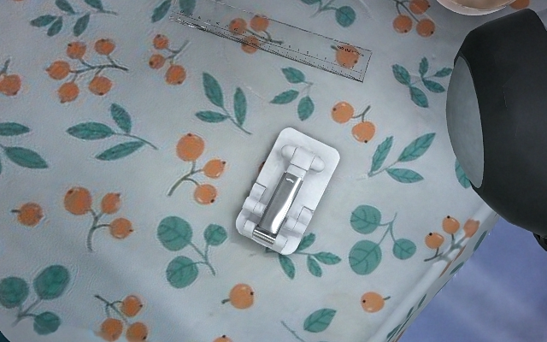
<question>Checking: how far is the spot at (198, 276) from my camera right now?
A: 0.5 ft
B: 0.9 ft
C: 3.8 ft
D: 1.9 ft</question>
<answer>C</answer>
<question>What distance is the spot at (355, 85) from the camera at?
A: 2.0 ft
B: 4.1 ft</question>
<answer>B</answer>
<question>Checking: how far is the clear plastic ruler @ (286, 45) from my camera right now?
A: 2.0 ft
B: 4.1 ft</question>
<answer>B</answer>
